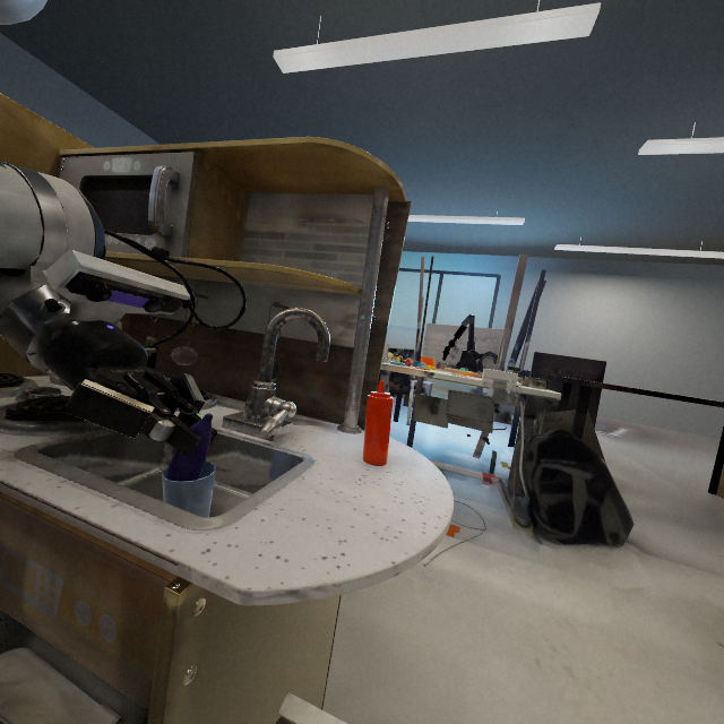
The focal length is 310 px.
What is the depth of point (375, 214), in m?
0.500
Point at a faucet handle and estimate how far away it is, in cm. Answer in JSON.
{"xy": [269, 425], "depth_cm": 40.3}
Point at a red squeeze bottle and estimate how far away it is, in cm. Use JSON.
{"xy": [384, 408], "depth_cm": 39.8}
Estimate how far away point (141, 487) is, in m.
0.391
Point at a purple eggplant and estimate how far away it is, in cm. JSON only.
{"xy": [178, 473], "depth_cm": 29.8}
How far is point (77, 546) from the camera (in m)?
0.218
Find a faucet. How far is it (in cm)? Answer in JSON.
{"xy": [269, 345], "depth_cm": 45.4}
